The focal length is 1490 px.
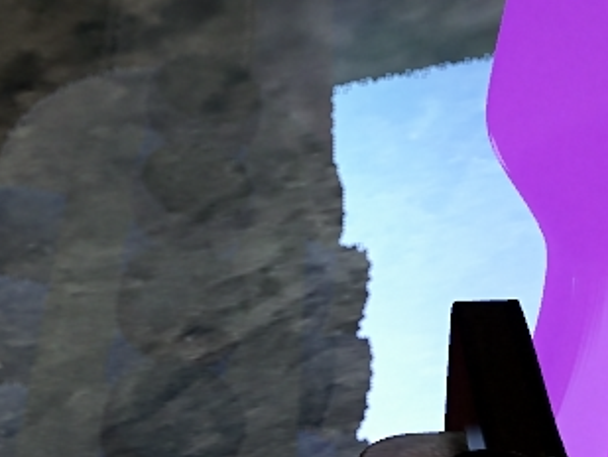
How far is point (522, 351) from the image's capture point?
0.495 ft

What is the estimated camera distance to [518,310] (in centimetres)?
16.0

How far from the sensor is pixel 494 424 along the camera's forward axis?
137 mm

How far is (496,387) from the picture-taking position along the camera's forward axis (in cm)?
14.4

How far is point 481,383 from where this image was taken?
0.145 m

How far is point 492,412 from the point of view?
0.456 feet

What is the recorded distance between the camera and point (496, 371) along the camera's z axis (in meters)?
0.147

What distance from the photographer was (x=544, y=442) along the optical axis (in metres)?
0.134
